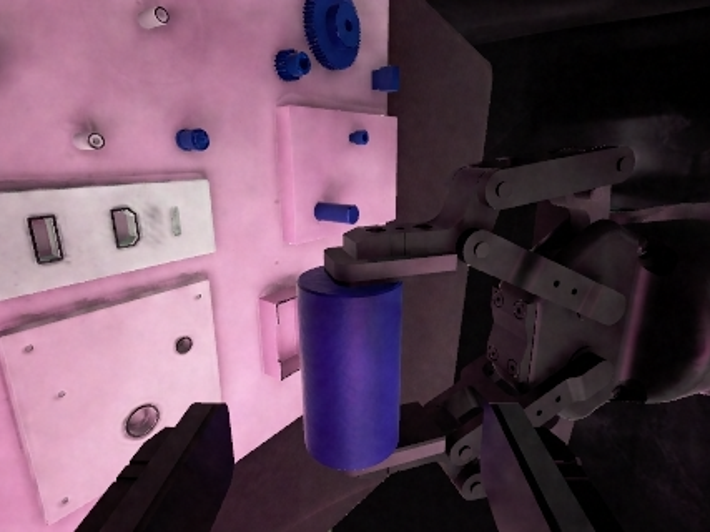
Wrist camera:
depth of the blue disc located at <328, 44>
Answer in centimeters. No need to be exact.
about 33 centimeters
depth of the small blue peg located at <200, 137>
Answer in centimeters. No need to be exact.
about 25 centimeters
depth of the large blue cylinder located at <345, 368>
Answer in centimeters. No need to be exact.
about 12 centimeters
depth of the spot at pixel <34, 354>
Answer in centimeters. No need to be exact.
about 21 centimeters
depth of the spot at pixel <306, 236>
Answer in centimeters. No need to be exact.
about 34 centimeters
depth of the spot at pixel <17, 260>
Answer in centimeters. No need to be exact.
about 20 centimeters
